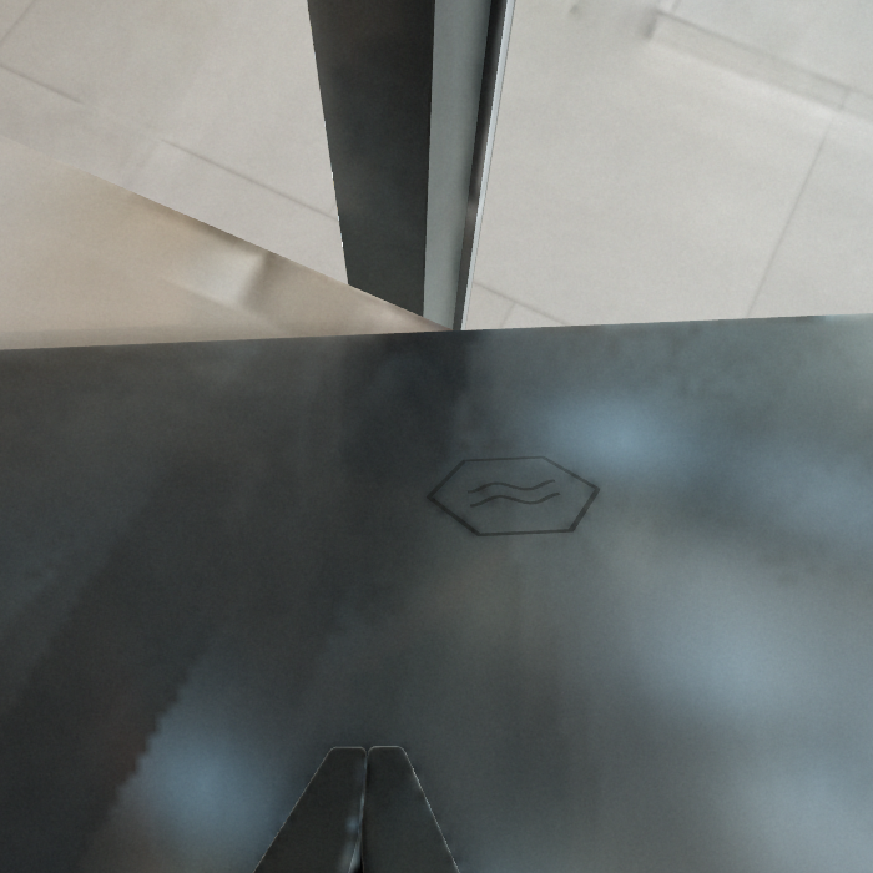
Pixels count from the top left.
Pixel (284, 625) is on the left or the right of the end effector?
I'd say left.
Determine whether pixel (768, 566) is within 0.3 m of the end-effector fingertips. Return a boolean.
True
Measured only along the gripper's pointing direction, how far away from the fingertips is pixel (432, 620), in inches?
It's 2 in.
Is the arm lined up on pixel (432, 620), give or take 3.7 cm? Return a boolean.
True
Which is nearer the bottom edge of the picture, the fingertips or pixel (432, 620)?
The fingertips are nearer the bottom of the picture than pixel (432, 620).
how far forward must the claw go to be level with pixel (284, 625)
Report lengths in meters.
Pixel (284, 625) is 0.05 m ahead.
